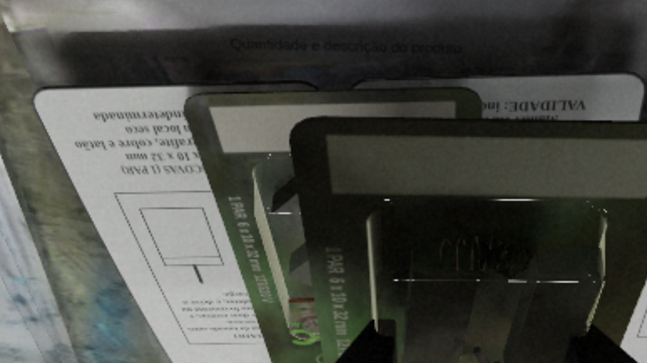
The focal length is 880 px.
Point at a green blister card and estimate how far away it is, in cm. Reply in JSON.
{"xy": [480, 353], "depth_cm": 14.4}
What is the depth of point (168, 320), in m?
0.222
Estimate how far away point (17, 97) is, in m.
0.182
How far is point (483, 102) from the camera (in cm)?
16.3
